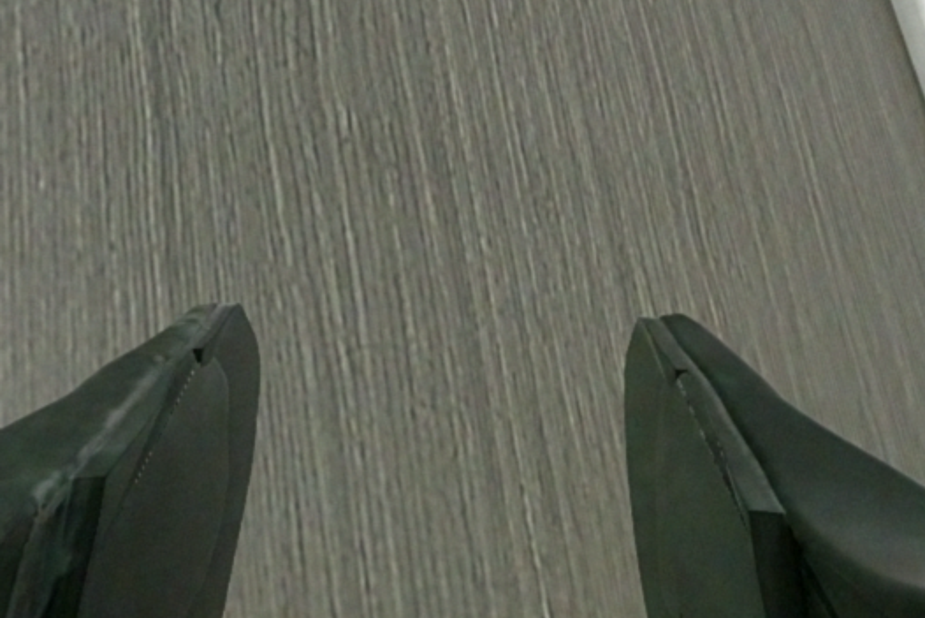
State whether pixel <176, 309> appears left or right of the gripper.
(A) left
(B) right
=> (A) left
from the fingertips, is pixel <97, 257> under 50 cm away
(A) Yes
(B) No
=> (A) Yes
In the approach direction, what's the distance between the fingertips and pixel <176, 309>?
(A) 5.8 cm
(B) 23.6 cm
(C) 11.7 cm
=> (C) 11.7 cm
